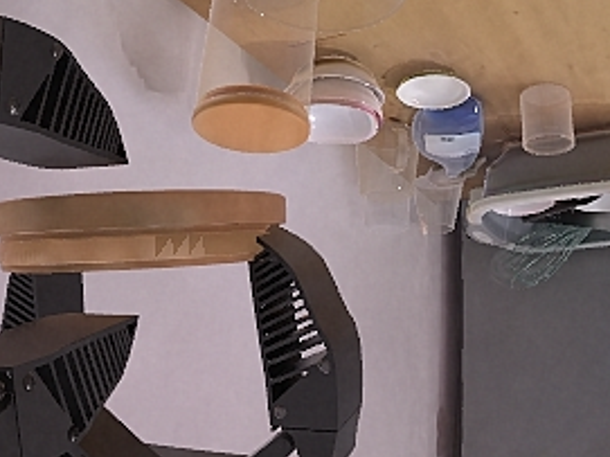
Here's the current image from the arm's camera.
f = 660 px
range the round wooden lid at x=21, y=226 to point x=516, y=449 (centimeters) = 104.5
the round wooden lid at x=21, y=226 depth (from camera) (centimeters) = 16.7
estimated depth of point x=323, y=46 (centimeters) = 70.8
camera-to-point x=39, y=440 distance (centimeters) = 12.6
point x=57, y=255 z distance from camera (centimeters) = 16.8
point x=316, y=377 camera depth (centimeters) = 18.9
